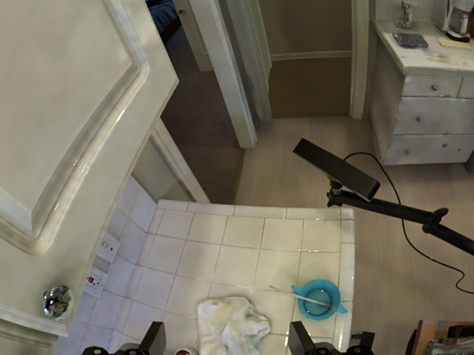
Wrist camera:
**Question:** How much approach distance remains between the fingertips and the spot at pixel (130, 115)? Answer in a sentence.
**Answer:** In the gripper's forward direction, the gap from the tips to the spot at pixel (130, 115) measures 0.094 metres.

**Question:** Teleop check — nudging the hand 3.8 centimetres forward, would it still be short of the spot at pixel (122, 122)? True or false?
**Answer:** True

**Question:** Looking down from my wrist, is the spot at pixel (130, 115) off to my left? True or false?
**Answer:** True

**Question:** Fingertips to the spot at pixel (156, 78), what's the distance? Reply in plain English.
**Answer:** Straight-line range from the fingertips to the spot at pixel (156, 78): 0.291 metres.

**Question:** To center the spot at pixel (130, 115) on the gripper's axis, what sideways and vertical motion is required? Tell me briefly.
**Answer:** Shift 0.107 metres left and 0.180 metres up.

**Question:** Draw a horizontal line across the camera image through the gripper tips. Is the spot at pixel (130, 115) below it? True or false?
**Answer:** False.

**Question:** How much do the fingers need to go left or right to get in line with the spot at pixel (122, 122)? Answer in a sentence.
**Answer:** Compared with the fingertips, the spot at pixel (122, 122) sits off to the side by 0.111 metres left.

